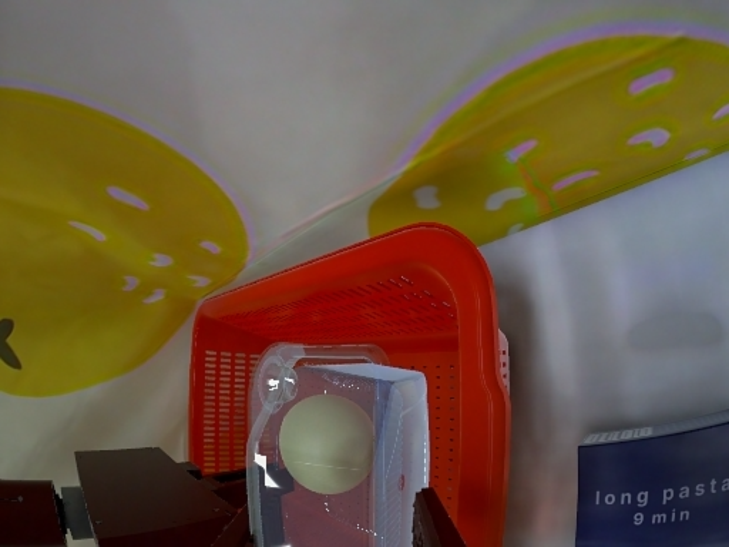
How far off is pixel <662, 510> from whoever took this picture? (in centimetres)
I'd say 9.6 centimetres.
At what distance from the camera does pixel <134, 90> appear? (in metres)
The depth is 0.097 metres.
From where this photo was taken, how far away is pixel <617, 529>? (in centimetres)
Around 10.9 centimetres.
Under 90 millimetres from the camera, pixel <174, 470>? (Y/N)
N
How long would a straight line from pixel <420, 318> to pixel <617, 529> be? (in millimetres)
It's about 174 millimetres.
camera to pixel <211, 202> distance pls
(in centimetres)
17.7 centimetres from the camera.
